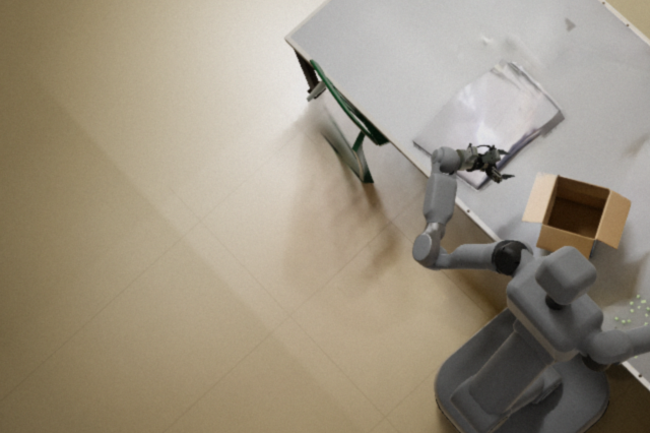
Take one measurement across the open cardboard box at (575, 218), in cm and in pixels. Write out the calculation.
Actual size: about 36.3 cm
Endpoints: (527, 204), (622, 232)
Size in the image = sqrt((622 - 527)^2 + (232 - 204)^2) = 99 px
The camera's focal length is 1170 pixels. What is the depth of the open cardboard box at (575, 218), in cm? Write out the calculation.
Distance from the camera = focal length * actual size / size in the image = 1170 * 36.3 / 99 = 429.0 cm
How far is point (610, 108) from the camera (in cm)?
464.7
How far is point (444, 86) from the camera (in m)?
4.749
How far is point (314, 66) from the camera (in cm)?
466.8
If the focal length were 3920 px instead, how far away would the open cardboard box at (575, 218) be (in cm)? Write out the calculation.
Distance from the camera = focal length * actual size / size in the image = 3920 * 36.3 / 99 = 1437.3 cm
